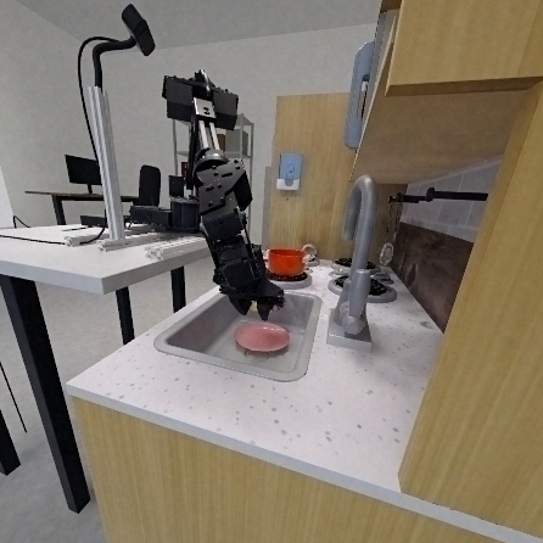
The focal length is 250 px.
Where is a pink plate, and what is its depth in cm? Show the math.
Location: (266, 331)
Endpoints: (233, 337), (289, 337)
Apparent size = 289 - 233 = 56 px
Actual size ≈ 9.8 cm
Distance = focal length × actual size / apparent size = 250 × 9.8 / 56 = 43.8 cm
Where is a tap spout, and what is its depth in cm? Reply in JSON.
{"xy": [368, 216], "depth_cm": 29.2}
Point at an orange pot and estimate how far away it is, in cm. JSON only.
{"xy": [276, 259], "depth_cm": 51.9}
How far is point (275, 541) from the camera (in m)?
0.205
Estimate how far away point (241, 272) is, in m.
0.256
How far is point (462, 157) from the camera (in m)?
0.307
